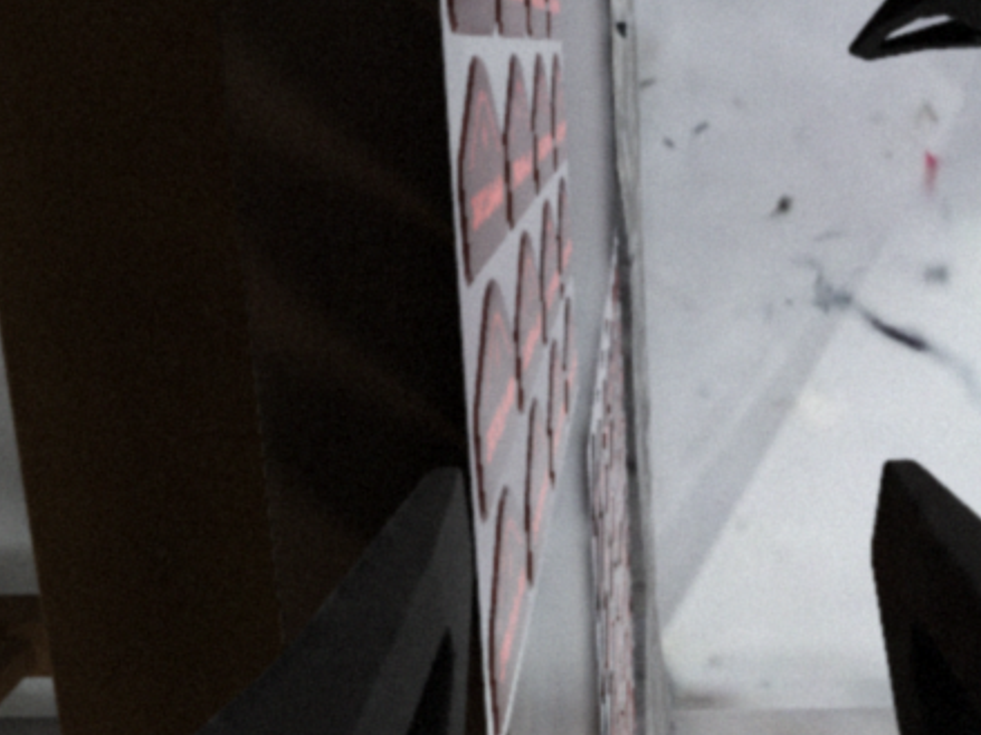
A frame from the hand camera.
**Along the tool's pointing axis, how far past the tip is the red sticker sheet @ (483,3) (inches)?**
2.3

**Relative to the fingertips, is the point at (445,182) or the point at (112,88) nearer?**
point at (445,182)

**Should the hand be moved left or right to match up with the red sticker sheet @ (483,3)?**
left

